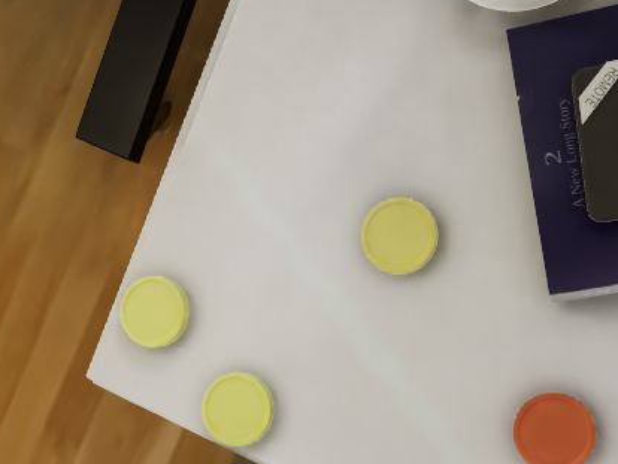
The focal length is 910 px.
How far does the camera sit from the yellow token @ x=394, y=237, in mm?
roughly 387 mm
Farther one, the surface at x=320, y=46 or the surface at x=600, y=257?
the surface at x=320, y=46
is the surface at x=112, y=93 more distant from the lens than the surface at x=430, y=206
yep
